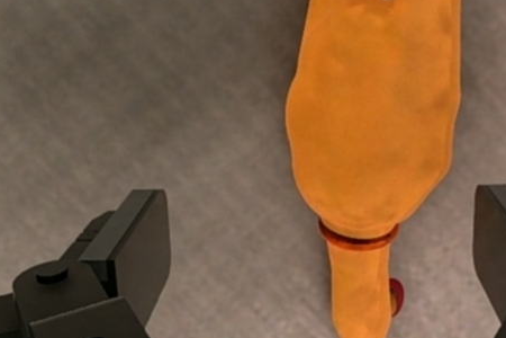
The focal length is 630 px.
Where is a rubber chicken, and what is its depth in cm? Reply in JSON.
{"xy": [407, 95], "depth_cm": 15.3}
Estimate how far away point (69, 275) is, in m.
0.104
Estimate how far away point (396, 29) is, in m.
0.154
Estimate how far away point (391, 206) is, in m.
0.165
